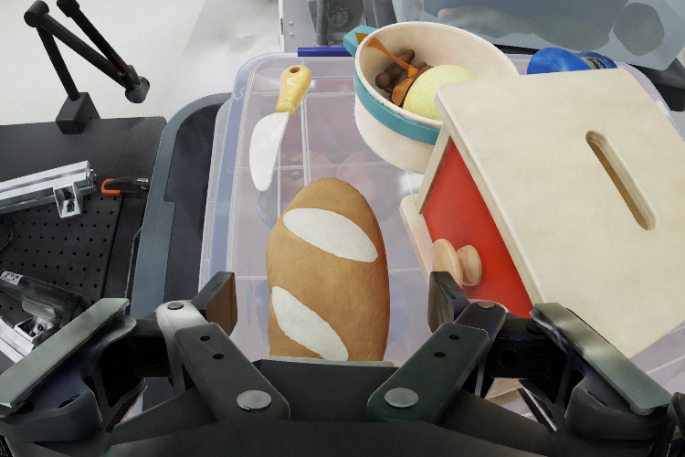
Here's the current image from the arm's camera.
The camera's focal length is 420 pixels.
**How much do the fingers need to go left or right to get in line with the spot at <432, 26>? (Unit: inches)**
right: 3.2 inches

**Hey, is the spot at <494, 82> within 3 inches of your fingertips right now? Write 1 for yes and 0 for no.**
0

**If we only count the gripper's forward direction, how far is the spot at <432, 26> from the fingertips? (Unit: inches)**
6.9 inches

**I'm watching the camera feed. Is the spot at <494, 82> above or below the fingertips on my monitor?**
above

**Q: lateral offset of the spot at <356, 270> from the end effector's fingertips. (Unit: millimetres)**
right: 11 millimetres

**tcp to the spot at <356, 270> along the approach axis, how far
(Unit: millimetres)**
28 millimetres

